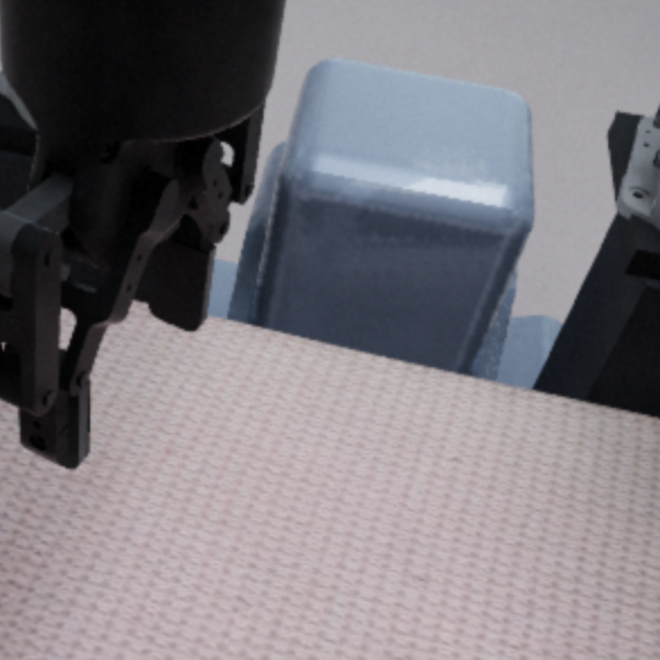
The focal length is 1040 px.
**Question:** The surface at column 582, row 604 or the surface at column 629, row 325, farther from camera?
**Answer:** The surface at column 629, row 325.

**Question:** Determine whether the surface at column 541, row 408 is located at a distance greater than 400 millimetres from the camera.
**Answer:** yes

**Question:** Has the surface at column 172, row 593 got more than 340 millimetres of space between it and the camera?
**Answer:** yes

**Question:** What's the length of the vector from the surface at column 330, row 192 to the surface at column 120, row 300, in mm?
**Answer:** I'd say 568 millimetres.

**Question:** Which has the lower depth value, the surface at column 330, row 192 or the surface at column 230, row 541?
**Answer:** The surface at column 230, row 541 is in front.

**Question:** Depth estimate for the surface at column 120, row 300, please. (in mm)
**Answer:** I'd say 298 millimetres.

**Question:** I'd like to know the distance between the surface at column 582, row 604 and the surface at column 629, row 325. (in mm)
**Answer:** Somewhere around 318 millimetres.

